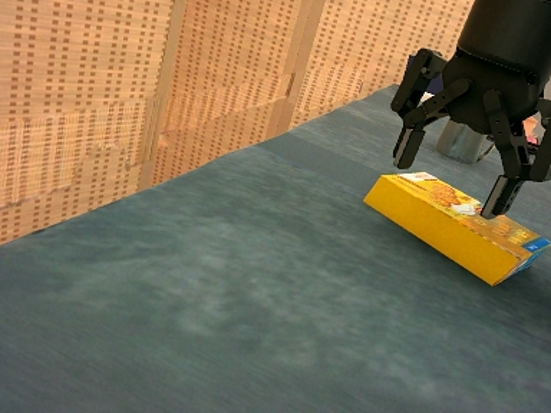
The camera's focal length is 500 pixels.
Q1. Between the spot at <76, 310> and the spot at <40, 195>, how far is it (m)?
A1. 0.865

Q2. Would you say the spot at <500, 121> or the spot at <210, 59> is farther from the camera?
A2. spot at <210, 59>

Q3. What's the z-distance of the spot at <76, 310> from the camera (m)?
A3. 0.268

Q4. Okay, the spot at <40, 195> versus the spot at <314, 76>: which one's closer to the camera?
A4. spot at <40, 195>

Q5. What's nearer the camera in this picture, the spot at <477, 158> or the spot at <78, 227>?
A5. spot at <78, 227>

